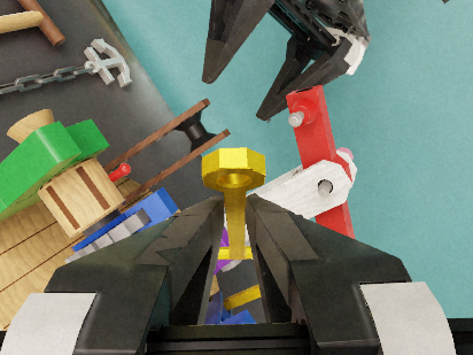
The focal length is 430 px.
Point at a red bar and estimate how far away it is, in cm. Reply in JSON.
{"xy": [302, 113], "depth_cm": 27.5}
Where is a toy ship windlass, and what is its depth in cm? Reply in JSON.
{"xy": [84, 206], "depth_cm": 26.9}
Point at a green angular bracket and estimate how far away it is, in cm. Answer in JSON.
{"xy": [38, 153], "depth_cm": 23.9}
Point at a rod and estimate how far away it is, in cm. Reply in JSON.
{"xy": [225, 168], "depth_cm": 12.7}
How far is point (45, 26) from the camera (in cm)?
45.7
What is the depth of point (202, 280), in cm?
13.2
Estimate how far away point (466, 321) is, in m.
0.087
